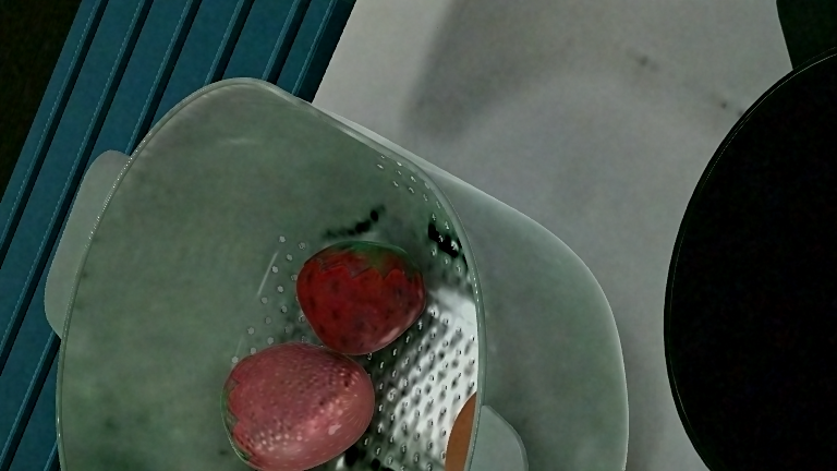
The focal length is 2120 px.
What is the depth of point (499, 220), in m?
0.646
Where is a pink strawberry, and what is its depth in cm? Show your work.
Location: (293, 430)
Edge pixels: (226, 431), (369, 377)
Apparent size = sqrt((369 - 226)^2 + (431 - 377)^2) = 153 px
Real size ≈ 5.7 cm
Distance = focal length * real size / apparent size = 2120 * 5.7 / 153 = 79.0 cm
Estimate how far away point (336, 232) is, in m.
0.815
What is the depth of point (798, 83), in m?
0.489
